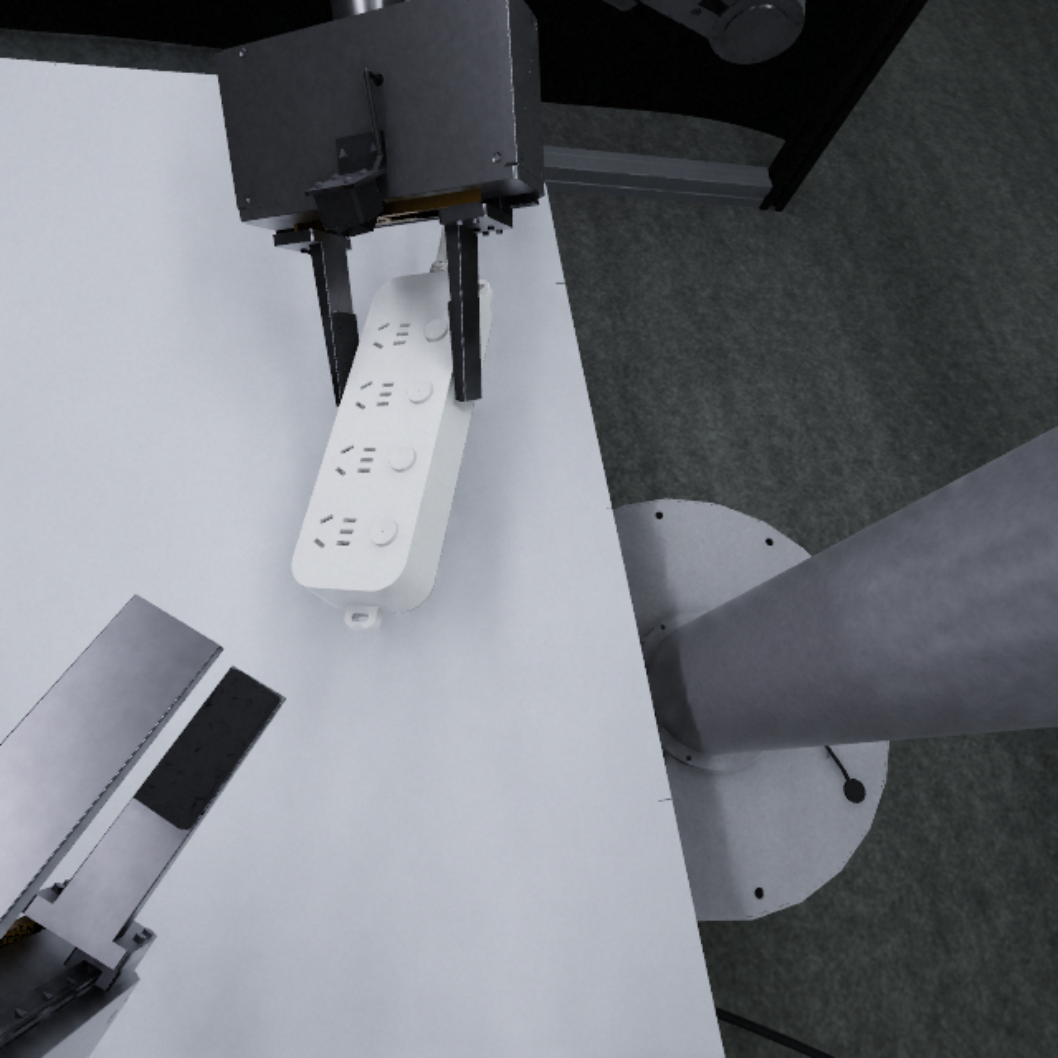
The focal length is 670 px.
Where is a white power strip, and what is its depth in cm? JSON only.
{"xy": [420, 422], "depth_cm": 35.7}
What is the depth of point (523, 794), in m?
0.400
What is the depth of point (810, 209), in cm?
159.9
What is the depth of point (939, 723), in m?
0.435
